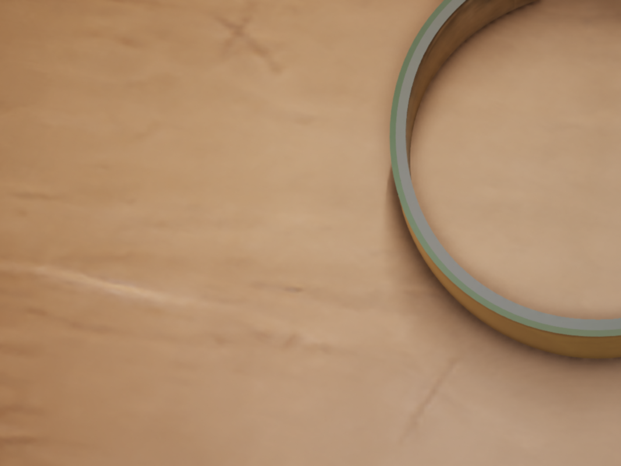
<question>What's the distance between the spot at pixel 520,363 and the spot at pixel 382,370? (in cm)</question>
<answer>They're about 2.8 cm apart.</answer>
<question>Measure how far the spot at pixel 236,53 and the spot at pixel 602,17 are from each other. (in cm)</question>
<answer>Roughly 7.9 cm in a straight line.</answer>
<question>Checking: how far is the spot at pixel 351,21 from the spot at pixel 255,337? (in cm)</question>
<answer>Just about 7.2 cm.</answer>
<question>What's the distance from my viewpoint to the spot at pixel 236,53? (in cm)</question>
<answer>The camera is 35.7 cm from the spot at pixel 236,53.</answer>
<question>So how far away from us is the spot at pixel 351,21 in this picture? (in cm)</question>
<answer>It's roughly 35.6 cm from the lens.</answer>
<question>Range to the spot at pixel 354,17? (in cm)</question>
<answer>35.6 cm, roughly.</answer>
